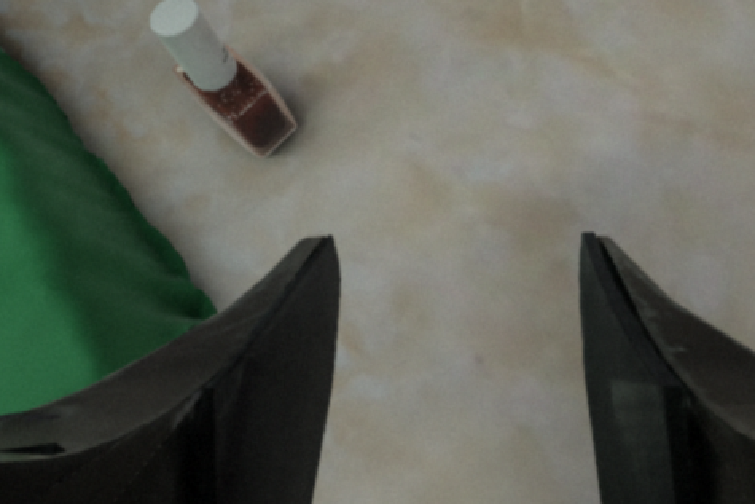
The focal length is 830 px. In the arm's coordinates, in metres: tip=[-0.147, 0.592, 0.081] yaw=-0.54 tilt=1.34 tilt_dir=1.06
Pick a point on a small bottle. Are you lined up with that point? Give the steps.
Small bottle: at (238, 102)
Where the gripper would land if lowered vertically: (515, 377)
Error right in the picture ≈ -0.088 m
Error up in the picture ≈ 0.087 m
Picture right, in the arm's axes = (cos(yaw), sin(yaw)) = (cos(-0.54), sin(-0.54)) = (0.858, -0.514)
Picture up, in the arm's axes = (-sin(yaw), cos(yaw)) = (0.514, 0.858)
Move = error right × picture right + error up × picture up = -0.088 × (0.858, -0.514) + 0.087 × (0.514, 0.858) = (-0.031, 0.120) m
Target = tip + move = (-0.147, 0.592) + (-0.031, 0.120) = (-0.178, 0.712) m
Length of the move = √((-0.031)² + 0.120²) = 0.124 m
Lined up (within 0.02 m)? 0.124 ≥ 0.02, so no
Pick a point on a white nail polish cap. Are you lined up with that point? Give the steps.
White nail polish cap: at (201, 51)
Where the gripper would land if lowered vertically: (515, 377)
Error right in the picture ≈ -0.092 m
Error up in the picture ≈ 0.094 m
Picture right, in the arm's axes = (cos(yaw), sin(yaw)) = (cos(-0.54), sin(-0.54)) = (0.858, -0.514)
Picture up, in the arm's axes = (-sin(yaw), cos(yaw)) = (0.514, 0.858)
Move = error right × picture right + error up × picture up = -0.092 × (0.858, -0.514) + 0.094 × (0.514, 0.858) = (-0.031, 0.128) m
Target = tip + move = (-0.147, 0.592) + (-0.031, 0.128) = (-0.178, 0.720) m
Length of the move = √((-0.031)² + 0.128²) = 0.132 m
Lined up (within 0.02 m)? 0.132 ≥ 0.02, so no
